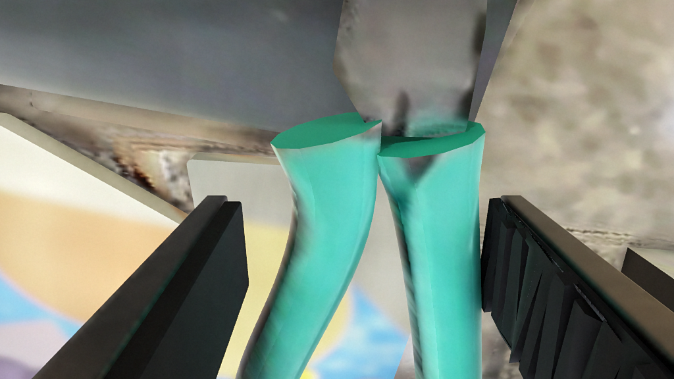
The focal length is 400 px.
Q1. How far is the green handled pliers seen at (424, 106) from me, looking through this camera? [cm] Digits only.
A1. 6.3

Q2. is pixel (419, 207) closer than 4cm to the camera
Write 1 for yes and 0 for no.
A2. 0

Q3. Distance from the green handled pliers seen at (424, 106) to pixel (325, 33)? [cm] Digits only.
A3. 6.7

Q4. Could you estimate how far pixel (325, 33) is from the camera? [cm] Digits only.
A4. 11.9

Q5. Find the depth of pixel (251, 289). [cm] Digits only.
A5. 15.3

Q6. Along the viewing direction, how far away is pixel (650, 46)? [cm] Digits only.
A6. 13.8

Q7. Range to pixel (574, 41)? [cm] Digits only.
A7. 13.6

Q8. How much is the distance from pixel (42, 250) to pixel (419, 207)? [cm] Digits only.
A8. 14.3

